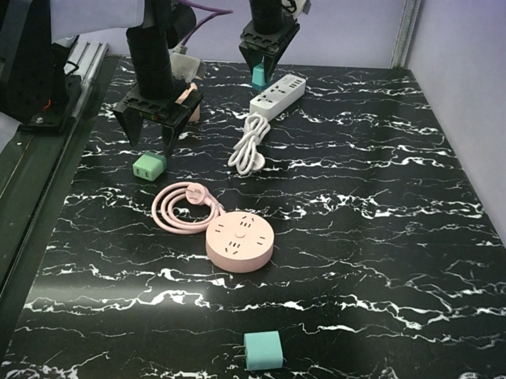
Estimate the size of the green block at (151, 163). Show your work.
True size: about 5.3 cm
Edge pixels: (138, 177), (160, 155)
Size in pixels = sqrt((160 - 138)^2 + (177 - 155)^2) = 31 px
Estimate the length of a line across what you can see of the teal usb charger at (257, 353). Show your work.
True size: about 4.3 cm
Edge pixels: (256, 332), (259, 369)
Size in pixels = sqrt((259 - 256)^2 + (369 - 332)^2) = 37 px
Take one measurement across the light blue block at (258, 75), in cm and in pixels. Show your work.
True size: about 4.8 cm
Edge pixels: (253, 68), (266, 87)
Size in pixels = sqrt((266 - 253)^2 + (87 - 68)^2) = 23 px
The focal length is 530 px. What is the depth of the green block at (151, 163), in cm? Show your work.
Depth = focal length * true size / size in pixels = 530 * 5.3 / 31 = 90.6 cm
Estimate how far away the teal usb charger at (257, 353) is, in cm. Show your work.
Depth = focal length * true size / size in pixels = 530 * 4.3 / 37 = 61.6 cm
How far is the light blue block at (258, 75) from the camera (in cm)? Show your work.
Depth = focal length * true size / size in pixels = 530 * 4.8 / 23 = 110.6 cm
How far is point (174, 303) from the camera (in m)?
0.712
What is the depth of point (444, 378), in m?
0.648
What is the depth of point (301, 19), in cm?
127.9
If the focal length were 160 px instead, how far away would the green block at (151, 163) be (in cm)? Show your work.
Depth = focal length * true size / size in pixels = 160 * 5.3 / 31 = 27.4 cm
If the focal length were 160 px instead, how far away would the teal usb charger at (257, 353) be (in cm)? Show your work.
Depth = focal length * true size / size in pixels = 160 * 4.3 / 37 = 18.6 cm
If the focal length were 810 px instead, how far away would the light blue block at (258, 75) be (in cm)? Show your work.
Depth = focal length * true size / size in pixels = 810 * 4.8 / 23 = 169.0 cm
